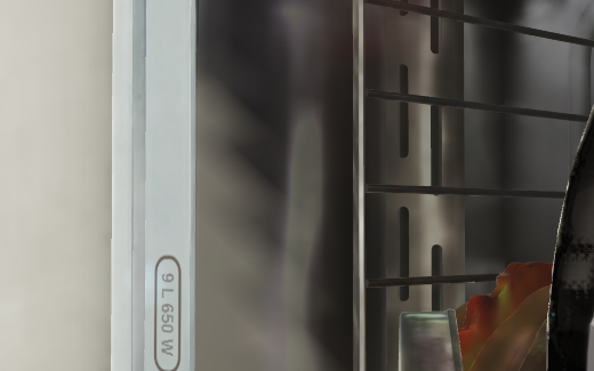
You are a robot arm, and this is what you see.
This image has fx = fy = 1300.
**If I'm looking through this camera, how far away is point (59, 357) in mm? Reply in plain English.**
323 millimeters from the camera.

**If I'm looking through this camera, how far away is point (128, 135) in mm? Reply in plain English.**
293 millimeters from the camera.

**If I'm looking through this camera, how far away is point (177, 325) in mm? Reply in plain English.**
281 millimeters from the camera.

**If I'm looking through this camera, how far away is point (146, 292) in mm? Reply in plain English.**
288 millimeters from the camera.

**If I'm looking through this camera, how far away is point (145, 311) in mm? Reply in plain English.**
288 millimeters from the camera.

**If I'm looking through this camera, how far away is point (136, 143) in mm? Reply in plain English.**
293 millimeters from the camera.

